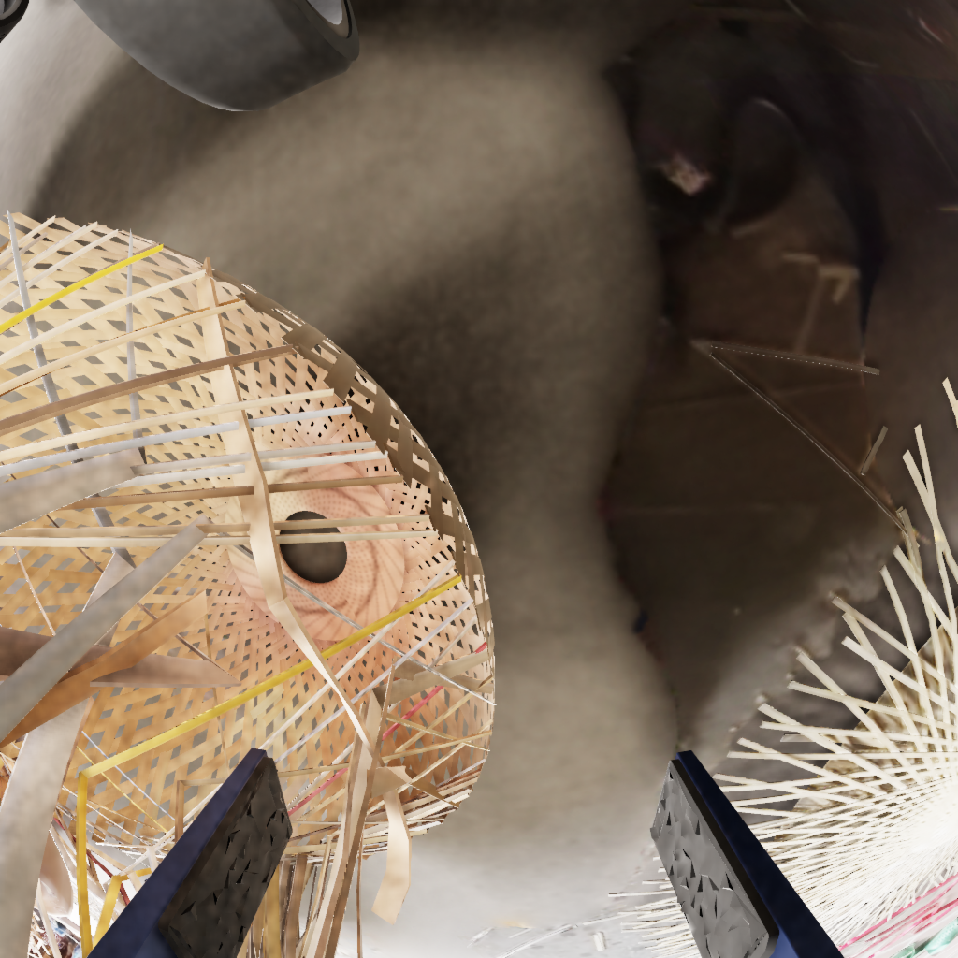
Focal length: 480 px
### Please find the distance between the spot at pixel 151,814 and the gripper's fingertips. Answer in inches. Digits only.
6.8

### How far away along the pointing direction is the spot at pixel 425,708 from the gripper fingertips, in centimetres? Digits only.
10.5

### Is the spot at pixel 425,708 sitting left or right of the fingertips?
left

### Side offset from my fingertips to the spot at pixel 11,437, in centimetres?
17.4 left

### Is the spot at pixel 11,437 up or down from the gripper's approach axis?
up

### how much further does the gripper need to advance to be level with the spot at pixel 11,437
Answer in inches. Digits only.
1.5

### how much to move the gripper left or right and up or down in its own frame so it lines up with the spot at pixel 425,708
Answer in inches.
0.9 left, 1.5 down

